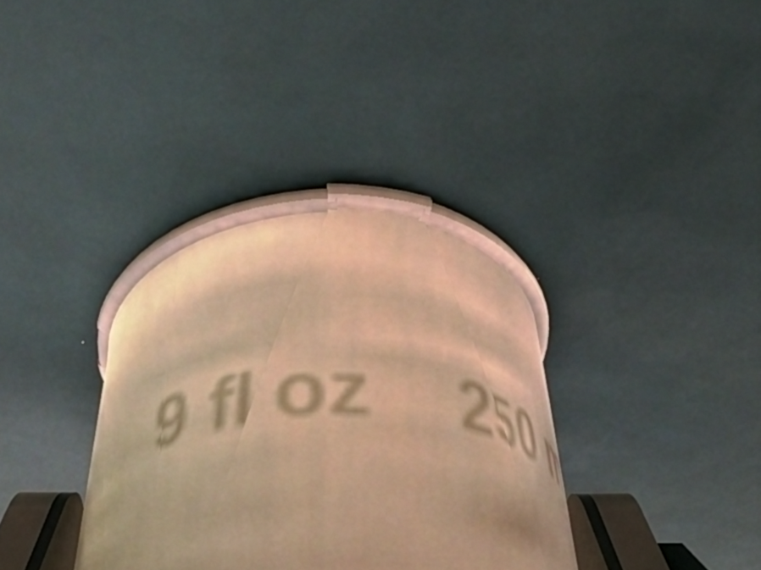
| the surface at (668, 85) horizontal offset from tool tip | right by 3.9 centimeters |
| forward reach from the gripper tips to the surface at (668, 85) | 1.5 centimeters |
